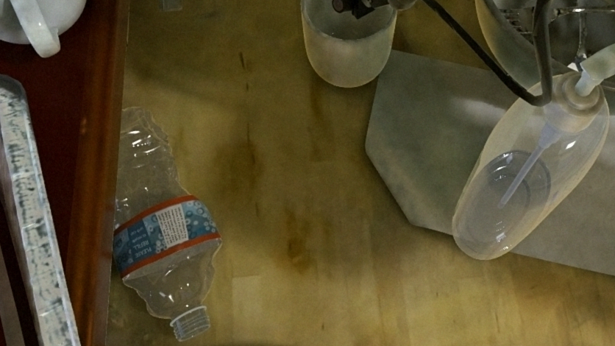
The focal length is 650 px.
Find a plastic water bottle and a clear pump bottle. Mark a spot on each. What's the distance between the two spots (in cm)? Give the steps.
Plastic water bottle: pixel (157, 265), depth ≈ 50.0 cm
Clear pump bottle: pixel (519, 185), depth ≈ 40.5 cm
Offset across the image ≈ 26.7 cm
Depth offset = 50.0 - 40.5 = 9.5 cm
Straight-line distance = √(offset across the image² + depth offset²) = √(26.7² + 9.5²) = 28.3 cm
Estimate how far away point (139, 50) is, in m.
0.642
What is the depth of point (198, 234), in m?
0.519
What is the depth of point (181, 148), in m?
0.597
